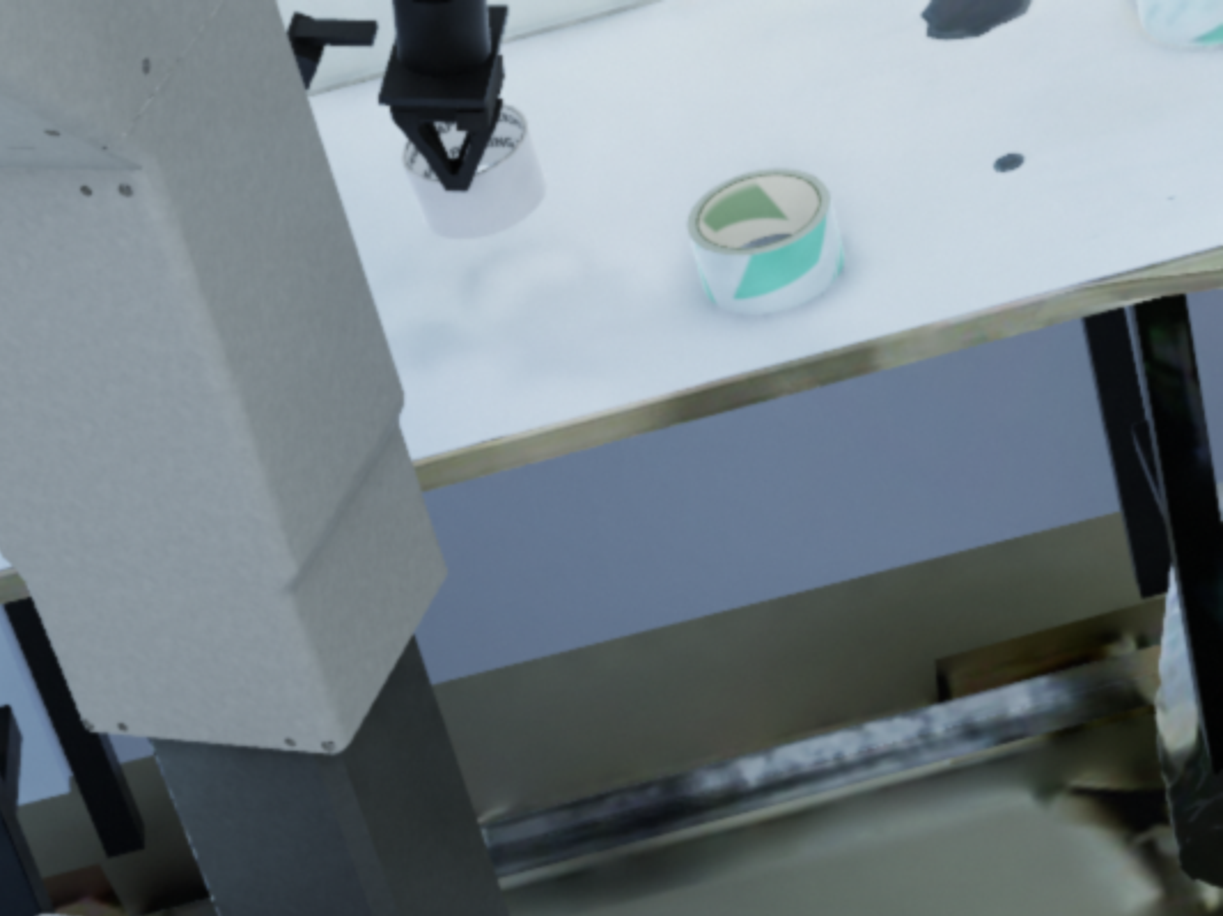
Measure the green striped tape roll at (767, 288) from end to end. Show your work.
True size ~ 9.1 cm
Endpoints: (695, 258), (837, 223)
Size in the image = sqrt((837 - 695)**2 + (258 - 223)**2) = 146 px
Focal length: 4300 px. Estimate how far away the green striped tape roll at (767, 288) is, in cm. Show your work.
Distance from the camera = focal length * true size / size in the image = 4300 * 9.1 / 146 = 268.0 cm
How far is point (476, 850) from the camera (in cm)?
249.6
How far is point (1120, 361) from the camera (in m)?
3.133
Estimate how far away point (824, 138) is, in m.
2.808
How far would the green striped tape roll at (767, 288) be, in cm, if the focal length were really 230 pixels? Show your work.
Distance from the camera = focal length * true size / size in the image = 230 * 9.1 / 146 = 14.3 cm
